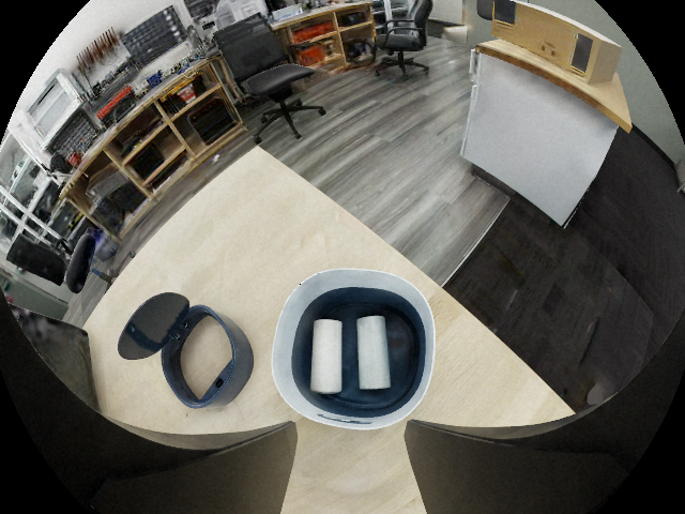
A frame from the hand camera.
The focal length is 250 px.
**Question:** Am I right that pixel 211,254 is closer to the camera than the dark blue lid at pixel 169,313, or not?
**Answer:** no

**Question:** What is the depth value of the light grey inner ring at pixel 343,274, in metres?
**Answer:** about 0.223 m

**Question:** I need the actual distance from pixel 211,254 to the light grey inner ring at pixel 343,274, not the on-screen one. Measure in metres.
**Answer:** about 0.283 m

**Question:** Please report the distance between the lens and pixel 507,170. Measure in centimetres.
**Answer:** about 117.4 cm

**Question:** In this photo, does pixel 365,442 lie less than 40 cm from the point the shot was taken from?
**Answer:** yes

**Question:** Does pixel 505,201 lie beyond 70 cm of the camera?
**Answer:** yes

